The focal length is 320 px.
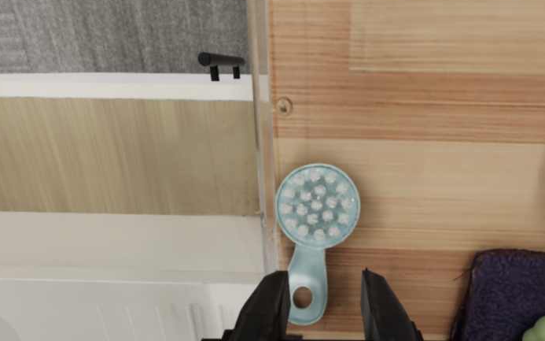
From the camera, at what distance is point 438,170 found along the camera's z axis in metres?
0.152

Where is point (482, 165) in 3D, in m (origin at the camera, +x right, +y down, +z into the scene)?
(0.105, -0.003, 0.147)

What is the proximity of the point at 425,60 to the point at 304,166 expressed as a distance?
0.072 metres

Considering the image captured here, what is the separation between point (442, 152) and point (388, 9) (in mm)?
69

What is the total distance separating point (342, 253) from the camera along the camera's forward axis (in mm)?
174

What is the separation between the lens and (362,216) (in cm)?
16.6

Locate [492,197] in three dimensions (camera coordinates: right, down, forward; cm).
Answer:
(11.4, 1.3, 15.0)

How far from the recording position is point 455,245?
161 millimetres

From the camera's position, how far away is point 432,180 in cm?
15.4

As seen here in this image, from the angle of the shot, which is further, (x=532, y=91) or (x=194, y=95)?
(x=194, y=95)

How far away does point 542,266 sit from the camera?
0.476 ft

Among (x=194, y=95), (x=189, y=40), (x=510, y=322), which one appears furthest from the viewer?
(x=189, y=40)

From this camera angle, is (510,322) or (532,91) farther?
(510,322)

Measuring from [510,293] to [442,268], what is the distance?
3.7 cm

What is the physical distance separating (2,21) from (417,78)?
954 millimetres

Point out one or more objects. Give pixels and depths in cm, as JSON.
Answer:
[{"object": "kitchen cabinet", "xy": [97, 89], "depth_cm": 30.0}, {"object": "light blue brush", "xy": [314, 221], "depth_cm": 13.9}]

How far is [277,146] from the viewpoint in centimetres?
16.3

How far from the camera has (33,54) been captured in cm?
82.8
